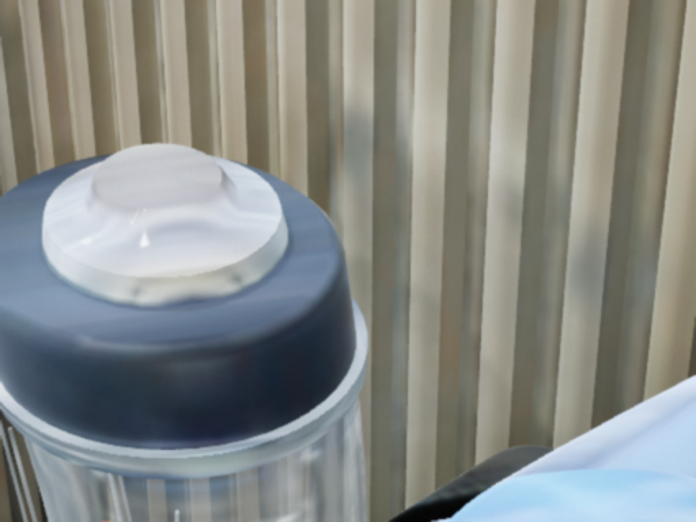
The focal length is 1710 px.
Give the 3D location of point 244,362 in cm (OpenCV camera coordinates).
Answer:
(-3.3, 3.2, 54.2)

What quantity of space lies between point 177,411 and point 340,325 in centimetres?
6.6

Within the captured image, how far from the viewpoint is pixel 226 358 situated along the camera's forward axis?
53.8 cm

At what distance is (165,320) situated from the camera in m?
0.545

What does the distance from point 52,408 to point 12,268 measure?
0.050 m

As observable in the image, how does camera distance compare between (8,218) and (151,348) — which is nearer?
(151,348)

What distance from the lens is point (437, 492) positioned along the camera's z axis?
59.4 cm

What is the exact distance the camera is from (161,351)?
534 millimetres

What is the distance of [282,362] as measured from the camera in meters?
0.551

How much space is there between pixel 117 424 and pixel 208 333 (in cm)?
4.4

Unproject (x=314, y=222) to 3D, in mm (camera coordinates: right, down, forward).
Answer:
(-12, -14, 596)

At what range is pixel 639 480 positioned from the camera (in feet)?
0.889

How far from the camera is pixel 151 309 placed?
55.0cm

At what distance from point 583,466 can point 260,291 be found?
0.684 feet

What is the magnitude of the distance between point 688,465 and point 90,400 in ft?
0.726

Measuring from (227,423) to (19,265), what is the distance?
0.296 ft

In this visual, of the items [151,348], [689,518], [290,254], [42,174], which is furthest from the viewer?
[42,174]

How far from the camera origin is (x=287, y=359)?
0.552 meters

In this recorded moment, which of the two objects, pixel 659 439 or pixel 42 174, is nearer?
pixel 659 439

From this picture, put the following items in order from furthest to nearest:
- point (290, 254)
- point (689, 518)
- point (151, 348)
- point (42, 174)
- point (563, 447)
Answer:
point (42, 174) → point (290, 254) → point (151, 348) → point (563, 447) → point (689, 518)

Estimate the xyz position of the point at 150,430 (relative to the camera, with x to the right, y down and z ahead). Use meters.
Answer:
(-0.063, 0.054, 0.549)

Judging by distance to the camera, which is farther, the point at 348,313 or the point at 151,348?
the point at 348,313

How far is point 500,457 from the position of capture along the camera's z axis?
1.999 feet
